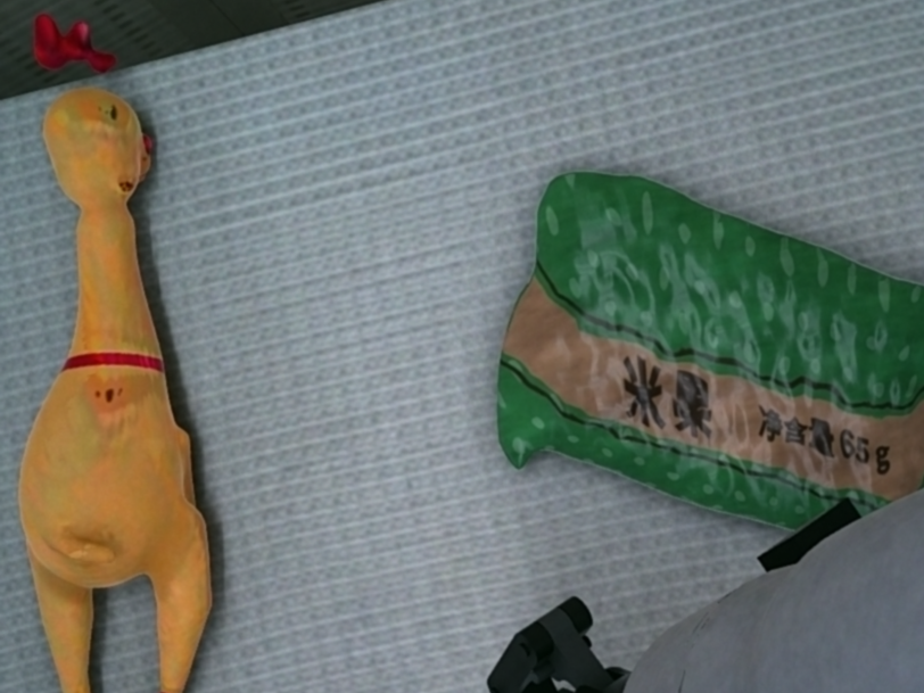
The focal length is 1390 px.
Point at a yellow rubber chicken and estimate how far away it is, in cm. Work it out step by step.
Pixel: (92, 514)
Edges: (25, 452), (181, 429)
Apparent size = √((181 − 25)² + (452 − 429)²) = 158 px
Real size ≈ 6.7 cm
Depth = focal length × real size ÷ apparent size = 1390 × 6.7 ÷ 158 = 58.9 cm
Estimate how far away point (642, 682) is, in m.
0.372
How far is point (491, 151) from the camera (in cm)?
65.8
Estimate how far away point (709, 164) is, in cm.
64.8
